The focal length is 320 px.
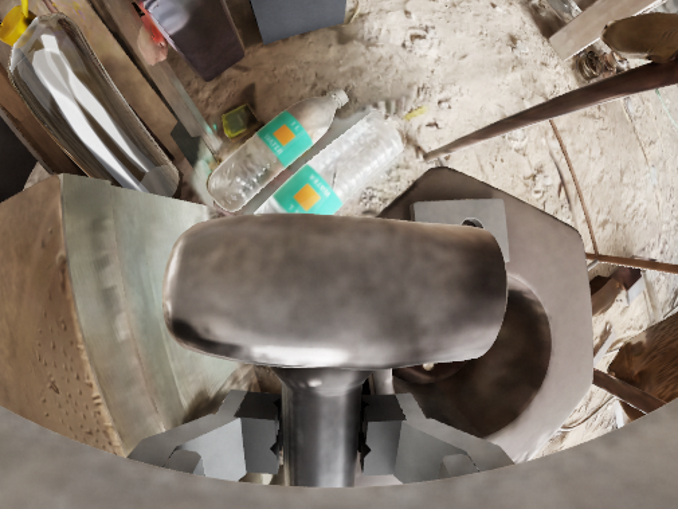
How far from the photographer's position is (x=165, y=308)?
0.064m

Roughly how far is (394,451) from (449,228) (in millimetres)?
56

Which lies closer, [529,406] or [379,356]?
[379,356]

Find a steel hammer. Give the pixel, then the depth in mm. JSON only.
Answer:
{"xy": [426, 300], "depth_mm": 60}

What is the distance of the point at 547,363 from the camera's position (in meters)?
0.120

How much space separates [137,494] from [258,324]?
38mm

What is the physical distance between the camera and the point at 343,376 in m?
0.064

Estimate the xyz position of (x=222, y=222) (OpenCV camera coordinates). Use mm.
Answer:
(-25, -7, 66)

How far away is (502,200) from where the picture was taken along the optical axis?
112 mm

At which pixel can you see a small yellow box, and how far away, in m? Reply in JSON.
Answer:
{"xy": [235, 125], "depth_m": 0.435}

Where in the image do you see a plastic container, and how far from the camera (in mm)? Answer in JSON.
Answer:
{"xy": [191, 28], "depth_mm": 303}

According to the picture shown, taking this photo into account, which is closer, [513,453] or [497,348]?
[513,453]

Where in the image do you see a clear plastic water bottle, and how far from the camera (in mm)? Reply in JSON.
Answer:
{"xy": [375, 144], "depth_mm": 413}

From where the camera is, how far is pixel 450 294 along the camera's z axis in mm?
60

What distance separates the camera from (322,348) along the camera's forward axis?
0.059 m

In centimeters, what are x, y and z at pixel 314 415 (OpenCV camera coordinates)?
(-0.5, 3.7, 6.6)

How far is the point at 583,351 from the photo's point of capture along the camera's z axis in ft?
0.391

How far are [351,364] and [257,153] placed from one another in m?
0.380

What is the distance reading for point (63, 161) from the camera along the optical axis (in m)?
0.263

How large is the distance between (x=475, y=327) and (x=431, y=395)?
13.0cm

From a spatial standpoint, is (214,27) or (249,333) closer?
(249,333)
